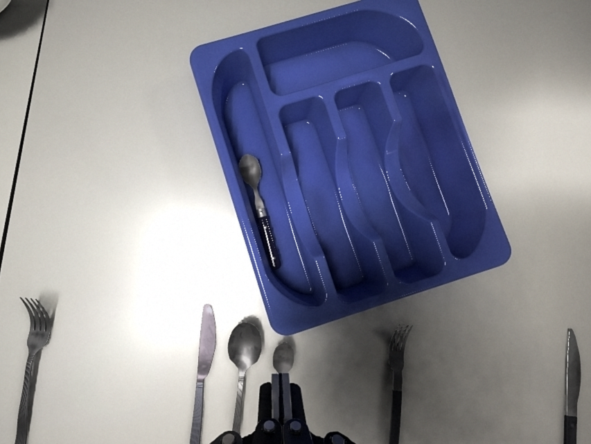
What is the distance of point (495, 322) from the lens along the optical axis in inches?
12.48

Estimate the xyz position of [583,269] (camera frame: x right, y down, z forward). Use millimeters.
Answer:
(372, 62, 338)

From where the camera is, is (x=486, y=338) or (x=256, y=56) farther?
(x=486, y=338)

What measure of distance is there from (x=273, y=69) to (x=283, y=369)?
15.42 inches

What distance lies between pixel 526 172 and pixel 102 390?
24.30 inches

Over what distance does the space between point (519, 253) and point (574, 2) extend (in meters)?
0.369

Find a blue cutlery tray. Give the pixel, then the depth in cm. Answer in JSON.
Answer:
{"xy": [329, 101], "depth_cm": 25.9}

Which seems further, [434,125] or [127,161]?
[434,125]

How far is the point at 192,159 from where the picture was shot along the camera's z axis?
0.278m

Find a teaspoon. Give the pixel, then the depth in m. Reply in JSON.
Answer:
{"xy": [252, 173], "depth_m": 0.284}

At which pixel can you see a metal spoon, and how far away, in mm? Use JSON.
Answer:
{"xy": [287, 359], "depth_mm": 276}

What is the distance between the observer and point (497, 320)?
318 millimetres

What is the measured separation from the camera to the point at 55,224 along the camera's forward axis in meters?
0.250

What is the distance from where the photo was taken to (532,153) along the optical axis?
13.36 inches

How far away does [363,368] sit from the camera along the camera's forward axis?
0.954 feet

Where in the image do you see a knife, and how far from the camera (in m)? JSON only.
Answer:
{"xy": [574, 377], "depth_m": 0.323}

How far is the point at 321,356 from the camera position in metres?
0.285

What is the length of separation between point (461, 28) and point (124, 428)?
687mm

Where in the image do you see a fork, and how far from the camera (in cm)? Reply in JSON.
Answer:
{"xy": [40, 336], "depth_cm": 23.8}

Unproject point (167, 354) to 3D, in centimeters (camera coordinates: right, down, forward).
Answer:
(-16.4, 16.5, 25.9)

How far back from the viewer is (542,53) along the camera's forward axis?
35.1cm

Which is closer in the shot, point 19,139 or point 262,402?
point 262,402
